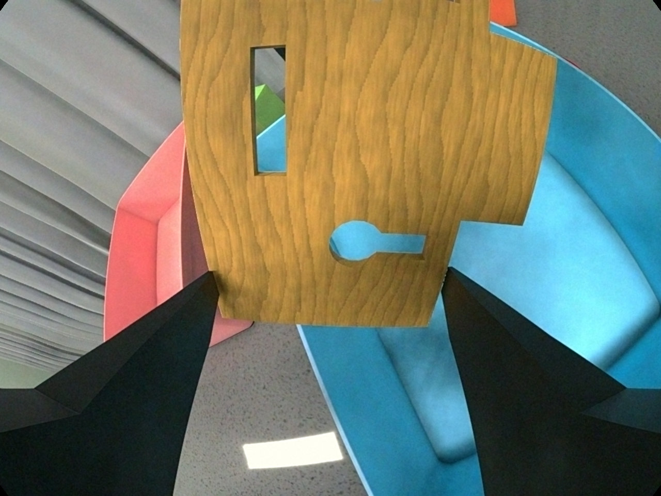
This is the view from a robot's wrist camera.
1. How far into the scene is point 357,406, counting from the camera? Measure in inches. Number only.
6
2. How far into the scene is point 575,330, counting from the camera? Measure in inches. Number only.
6
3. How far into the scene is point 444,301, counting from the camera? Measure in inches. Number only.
3
